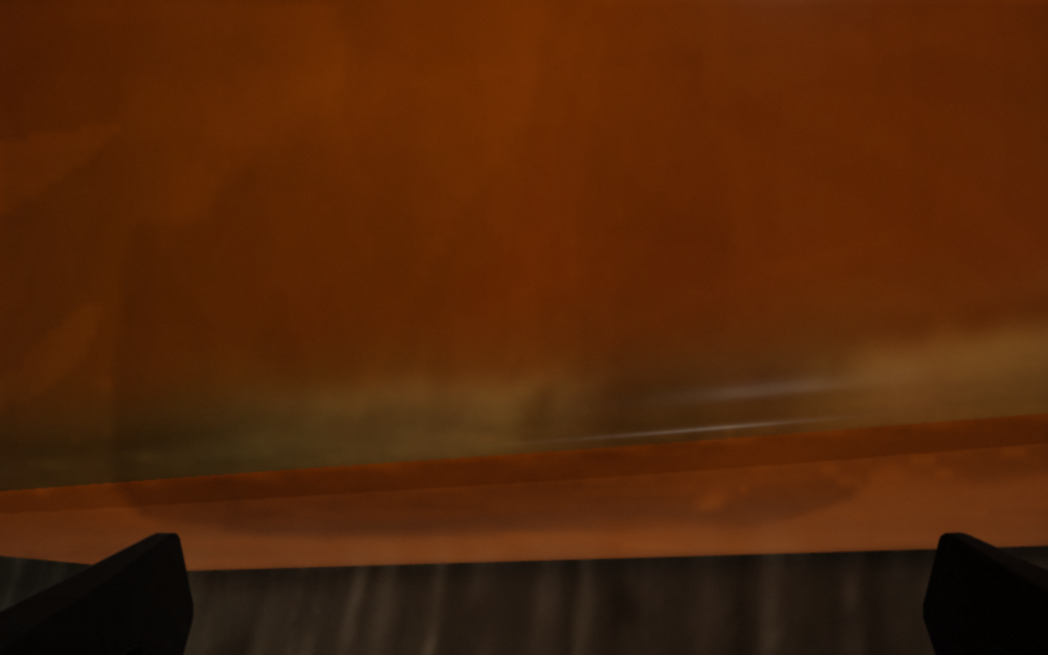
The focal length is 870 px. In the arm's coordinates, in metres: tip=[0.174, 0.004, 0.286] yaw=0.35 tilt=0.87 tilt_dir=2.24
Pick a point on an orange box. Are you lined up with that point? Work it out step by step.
Orange box: at (593, 525)
Going straight down, the gripper lands at: (744, 630)
Error right in the image ≈ -0.020 m
Error up in the image ≈ 0.019 m
Image right, in the arm's axes = (cos(yaw), sin(yaw)) = (cos(0.35), sin(0.35)) = (0.939, 0.343)
Image up, in the arm's axes = (-sin(yaw), cos(yaw)) = (-0.343, 0.939)
Move = error right × image right + error up × image up = -0.020 × (0.939, 0.343) + 0.019 × (-0.343, 0.939) = (-0.025, 0.011) m
New position = tip + move = (0.174, 0.004) + (-0.025, 0.011) = (0.149, 0.015) m
Distance to move = √((-0.025)² + 0.011²) = 0.027 m
Lined up (within 0.02 m)? 0.027 ≥ 0.02, so no
